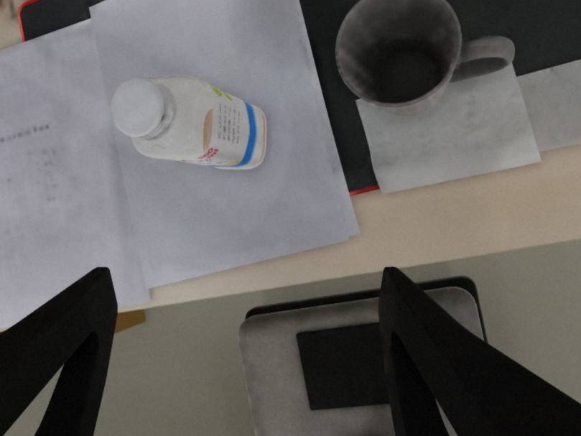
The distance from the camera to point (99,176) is 55.5 cm.
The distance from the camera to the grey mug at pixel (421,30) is 42.8 cm.
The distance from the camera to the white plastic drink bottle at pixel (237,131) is 42.9 cm.
